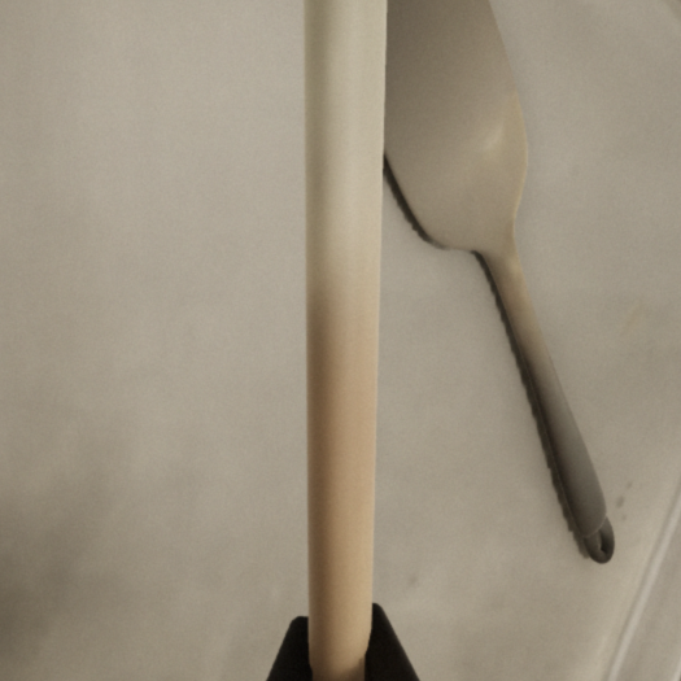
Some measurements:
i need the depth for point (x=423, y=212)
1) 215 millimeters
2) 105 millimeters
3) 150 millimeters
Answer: 1) 215 millimeters
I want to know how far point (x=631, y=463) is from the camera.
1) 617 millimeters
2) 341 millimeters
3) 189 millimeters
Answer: 2) 341 millimeters
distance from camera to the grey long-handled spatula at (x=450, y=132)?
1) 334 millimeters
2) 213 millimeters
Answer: 2) 213 millimeters
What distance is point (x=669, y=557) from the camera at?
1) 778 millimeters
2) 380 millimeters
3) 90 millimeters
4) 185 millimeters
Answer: 2) 380 millimeters
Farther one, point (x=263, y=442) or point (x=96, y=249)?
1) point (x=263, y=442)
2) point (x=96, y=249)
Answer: 1) point (x=263, y=442)
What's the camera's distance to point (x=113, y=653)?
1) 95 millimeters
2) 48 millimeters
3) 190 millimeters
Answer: 3) 190 millimeters
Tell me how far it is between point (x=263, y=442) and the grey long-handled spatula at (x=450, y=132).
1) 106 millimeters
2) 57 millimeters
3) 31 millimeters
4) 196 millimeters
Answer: 1) 106 millimeters
